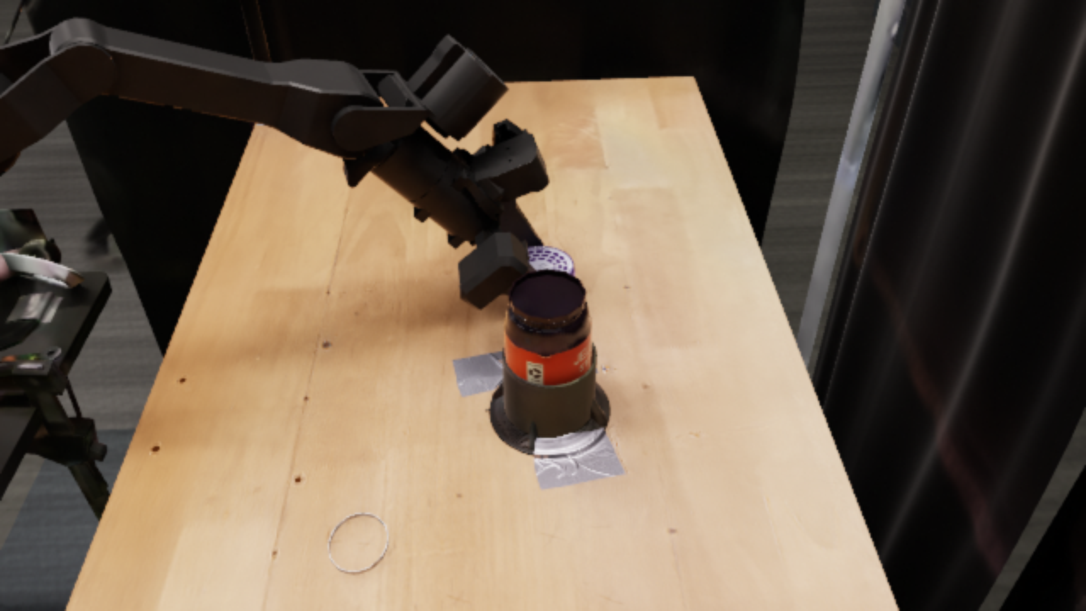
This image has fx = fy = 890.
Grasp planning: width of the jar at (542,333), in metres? Something like 0.07 m.
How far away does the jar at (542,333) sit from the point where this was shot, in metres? The depth is 0.68 m.
